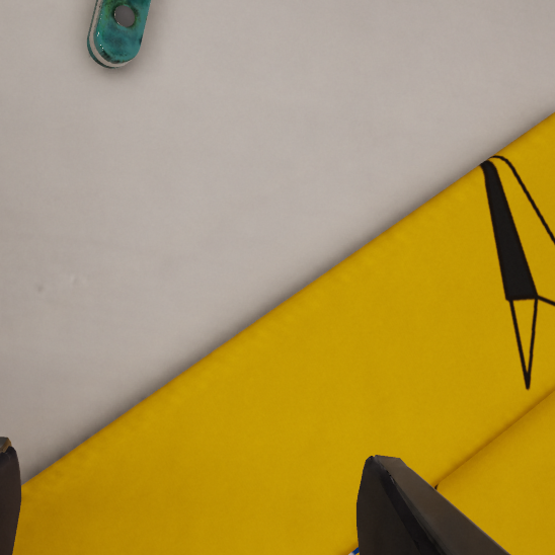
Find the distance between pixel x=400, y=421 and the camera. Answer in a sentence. That's 31.7 cm.
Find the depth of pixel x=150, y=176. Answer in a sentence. It's 29.8 cm away.
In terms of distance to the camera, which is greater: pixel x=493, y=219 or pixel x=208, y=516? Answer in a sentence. Pixel x=493, y=219 is the more distant one.
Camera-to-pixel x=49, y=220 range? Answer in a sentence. It's 28.1 cm away.
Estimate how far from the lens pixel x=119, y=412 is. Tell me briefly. Around 28.4 cm.
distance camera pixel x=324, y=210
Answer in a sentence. I'd estimate 32.7 cm.
